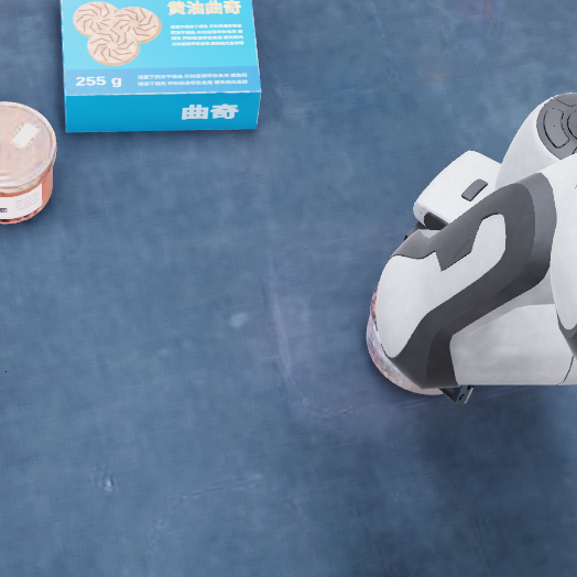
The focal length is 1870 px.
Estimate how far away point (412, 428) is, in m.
1.457
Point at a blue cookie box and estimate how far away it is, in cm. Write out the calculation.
Position in the image: (167, 21)
Edges: (61, 49), (256, 45)
Span in the image = √((256 - 61)² + (49 - 45)²) = 195 px
Physical span ≈ 16.2 cm
Distance = focal length · physical span / span in the image = 1870 · 16.2 / 195 = 155.4 cm
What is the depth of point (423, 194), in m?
1.311
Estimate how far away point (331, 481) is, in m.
1.428
